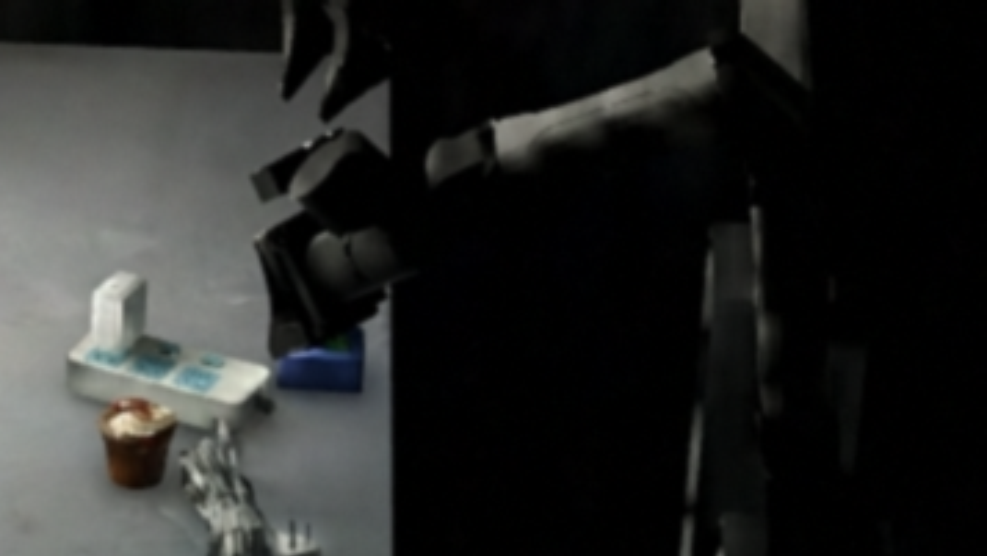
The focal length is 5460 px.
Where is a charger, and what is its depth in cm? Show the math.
Position in the image: (120, 313)
Opposite edges: (118, 271), (118, 353)
Apparent span = 353 - 271 = 82 px
Actual span ≈ 7.2 cm
Depth = focal length * actual span / apparent span = 5460 * 7.2 / 82 = 479.4 cm
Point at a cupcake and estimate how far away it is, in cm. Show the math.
Position in the image: (136, 435)
Opposite edges: (121, 486), (143, 398)
Apparent span = sqrt((143 - 121)^2 + (486 - 398)^2) = 91 px
Actual span ≈ 7.6 cm
Depth = focal length * actual span / apparent span = 5460 * 7.6 / 91 = 456.0 cm
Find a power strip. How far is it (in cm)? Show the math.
Position in the image: (192, 394)
Opposite edges: (69, 352), (275, 409)
Apparent span = sqrt((275 - 69)^2 + (409 - 352)^2) = 214 px
Actual span ≈ 18.7 cm
Depth = focal length * actual span / apparent span = 5460 * 18.7 / 214 = 477.1 cm
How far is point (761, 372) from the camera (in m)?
4.363
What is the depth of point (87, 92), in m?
5.122
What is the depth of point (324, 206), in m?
4.260
